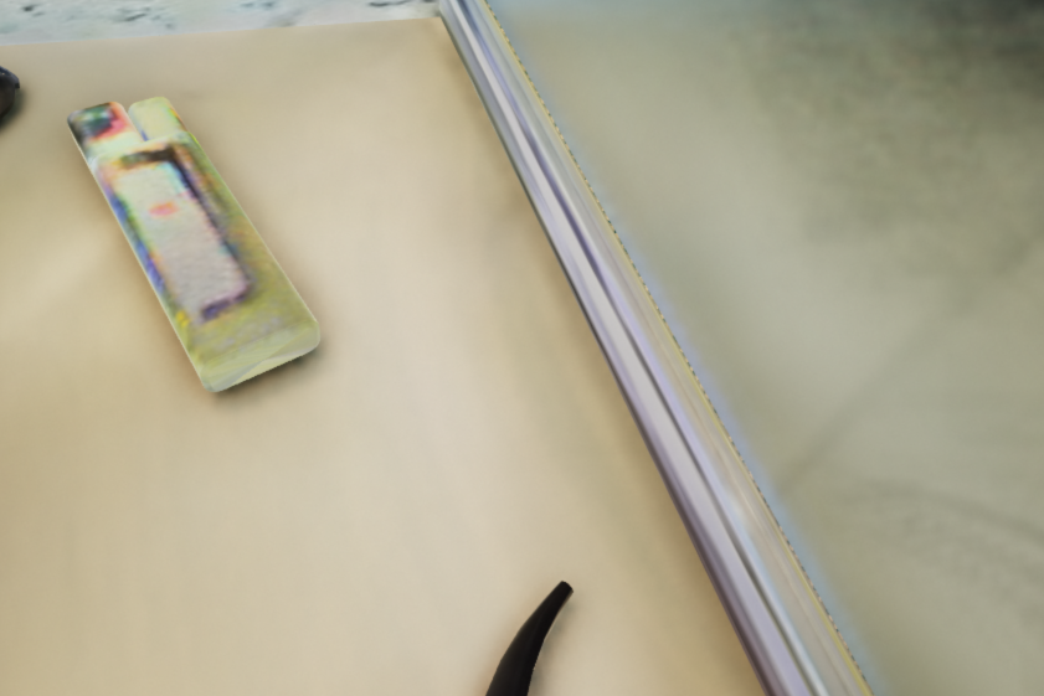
> Can the hand, opened 0.6 inches, get around the small flat rectangular block?
No.
> Say the depth of the small flat rectangular block. [inches] Answer in a sentence.
Its depth is about 6.6 inches.
